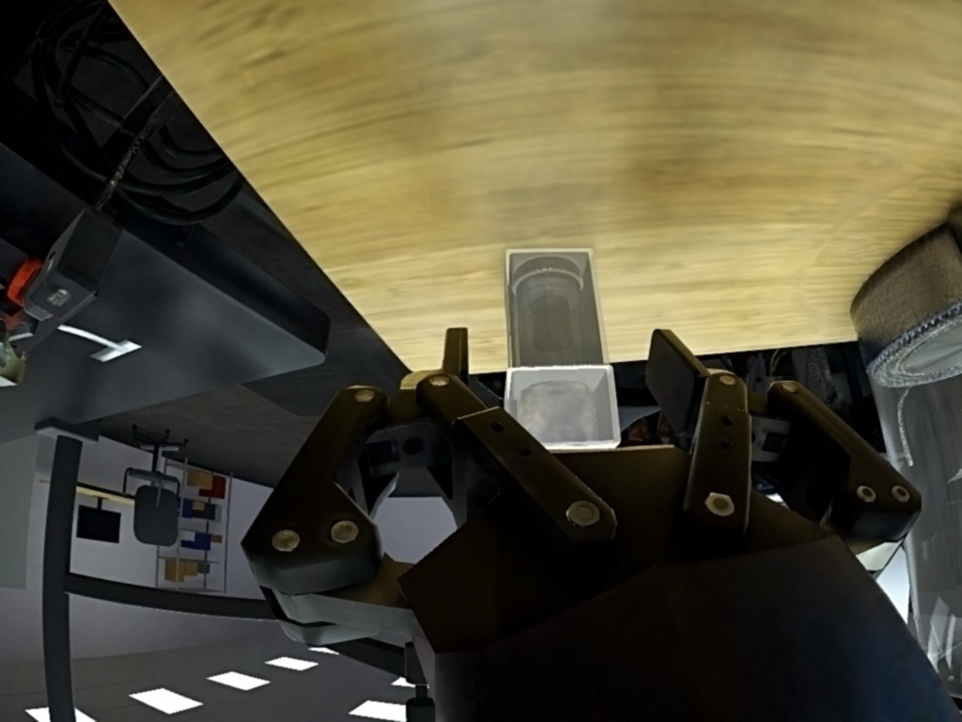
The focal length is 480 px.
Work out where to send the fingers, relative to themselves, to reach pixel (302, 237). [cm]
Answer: Approximately 9.7 centimeters left, 3.7 centimeters up and 2.1 centimeters forward.
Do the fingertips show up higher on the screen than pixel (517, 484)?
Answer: Yes.
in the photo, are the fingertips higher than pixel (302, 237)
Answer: No.
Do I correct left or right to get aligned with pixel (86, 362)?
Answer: Easy: left.
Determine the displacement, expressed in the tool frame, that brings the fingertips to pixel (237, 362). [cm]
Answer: In the end effector's own frame, reaching pixel (237, 362) takes a move of 18.3 centimeters left, 5.4 centimeters down and 9.6 centimeters forward.
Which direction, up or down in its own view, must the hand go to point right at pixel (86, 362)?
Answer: Go down.
